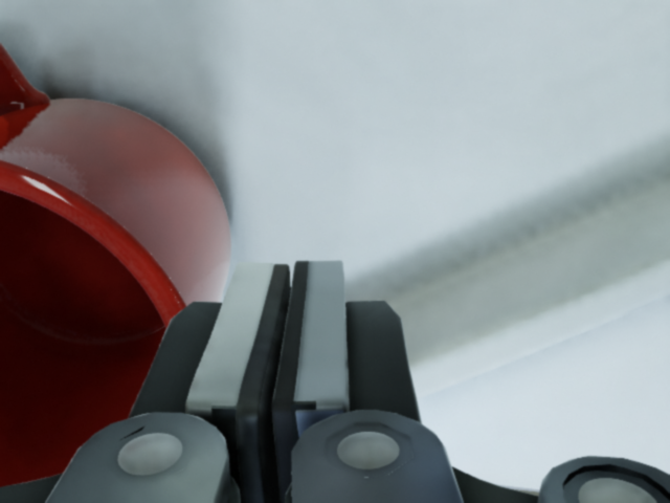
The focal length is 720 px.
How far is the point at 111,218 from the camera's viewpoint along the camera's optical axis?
125 mm

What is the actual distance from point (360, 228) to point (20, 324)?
106mm

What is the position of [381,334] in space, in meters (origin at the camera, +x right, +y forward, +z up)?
(0.005, 0.084, -0.010)

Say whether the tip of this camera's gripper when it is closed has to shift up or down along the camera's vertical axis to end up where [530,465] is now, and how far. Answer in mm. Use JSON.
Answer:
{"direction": "down", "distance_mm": 65}

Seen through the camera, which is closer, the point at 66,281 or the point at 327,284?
the point at 327,284

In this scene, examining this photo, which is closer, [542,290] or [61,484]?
[61,484]

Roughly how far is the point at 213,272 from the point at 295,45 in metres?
0.066

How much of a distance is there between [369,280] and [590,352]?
0.078 m

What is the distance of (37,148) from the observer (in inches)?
5.71

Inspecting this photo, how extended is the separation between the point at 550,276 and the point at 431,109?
2.22 inches

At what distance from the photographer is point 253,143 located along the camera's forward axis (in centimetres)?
20.4

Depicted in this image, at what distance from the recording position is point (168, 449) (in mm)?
57

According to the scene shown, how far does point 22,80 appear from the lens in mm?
182

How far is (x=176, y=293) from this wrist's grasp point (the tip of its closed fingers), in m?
0.036

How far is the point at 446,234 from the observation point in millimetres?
214

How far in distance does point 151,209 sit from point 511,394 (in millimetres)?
143

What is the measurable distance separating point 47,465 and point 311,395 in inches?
5.34

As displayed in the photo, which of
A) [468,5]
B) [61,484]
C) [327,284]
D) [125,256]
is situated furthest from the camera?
[468,5]

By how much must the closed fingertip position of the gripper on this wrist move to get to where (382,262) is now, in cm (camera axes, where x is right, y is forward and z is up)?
(2.0, 11.5, 0.6)

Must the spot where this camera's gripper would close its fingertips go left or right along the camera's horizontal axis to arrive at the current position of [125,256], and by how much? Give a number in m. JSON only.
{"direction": "left", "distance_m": 0.031}

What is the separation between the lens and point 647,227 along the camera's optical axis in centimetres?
19.7

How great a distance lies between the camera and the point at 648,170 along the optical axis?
0.206m

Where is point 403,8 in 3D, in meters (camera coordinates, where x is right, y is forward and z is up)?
(0.018, 0.190, 0.063)

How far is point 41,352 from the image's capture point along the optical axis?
217mm

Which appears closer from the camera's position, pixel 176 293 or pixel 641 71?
pixel 176 293

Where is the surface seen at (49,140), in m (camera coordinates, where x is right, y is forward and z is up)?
(-0.060, 0.151, 0.023)

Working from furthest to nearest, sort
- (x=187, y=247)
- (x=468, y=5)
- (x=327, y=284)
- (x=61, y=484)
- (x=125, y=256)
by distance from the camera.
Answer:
1. (x=468, y=5)
2. (x=187, y=247)
3. (x=125, y=256)
4. (x=327, y=284)
5. (x=61, y=484)
